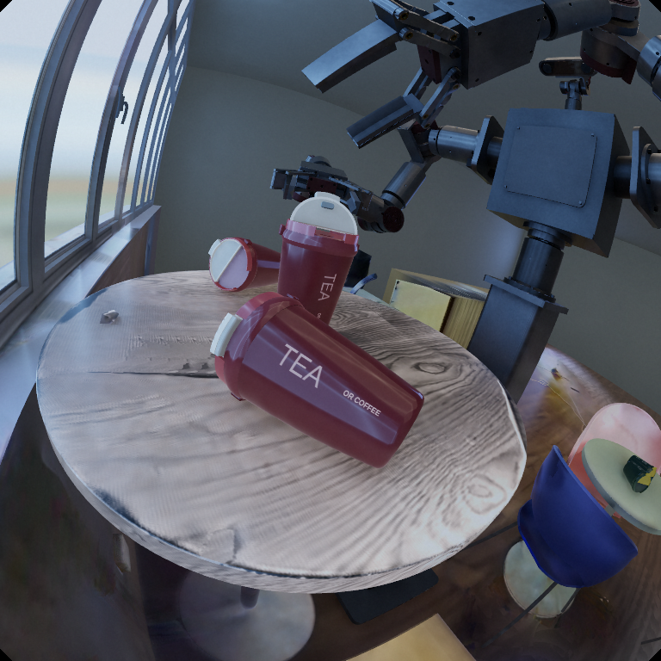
From where the picture was taken, the blue chair @ x=548, y=527 is about 69.4 cm away.
From the red cup @ x=355, y=400 to the blue chair @ x=548, y=527 it is 102.4 cm.
The camera is separated from the spot at x=379, y=389 by 19.0 cm.
Along the camera's viewing axis, the spot at x=305, y=243 is 30.9 cm out.
The camera is separated from the spot at x=564, y=487 by 66.0 cm.
